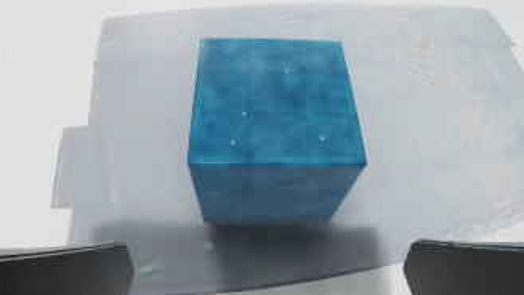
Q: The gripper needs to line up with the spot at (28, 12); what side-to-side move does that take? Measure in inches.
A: Estimate: 7.5 inches to the left.
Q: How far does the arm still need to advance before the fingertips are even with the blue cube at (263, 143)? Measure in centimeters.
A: 3.8 centimeters along the approach axis.
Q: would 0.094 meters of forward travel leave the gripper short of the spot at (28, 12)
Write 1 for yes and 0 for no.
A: 1
